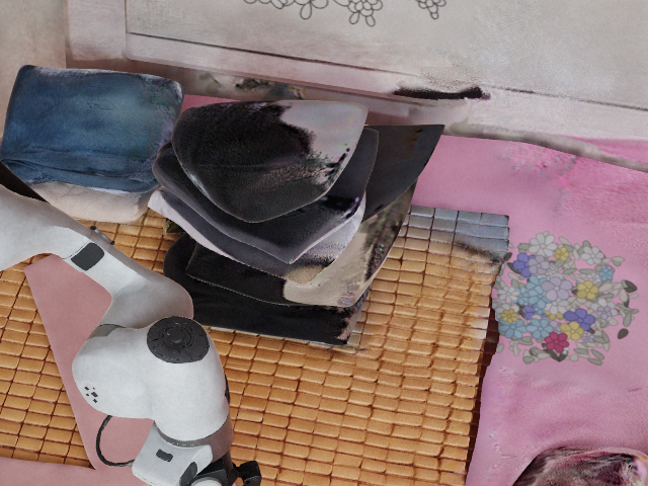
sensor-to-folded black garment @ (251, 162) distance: 257 cm
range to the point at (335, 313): 266 cm
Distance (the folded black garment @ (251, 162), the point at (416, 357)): 38 cm
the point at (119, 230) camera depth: 282 cm
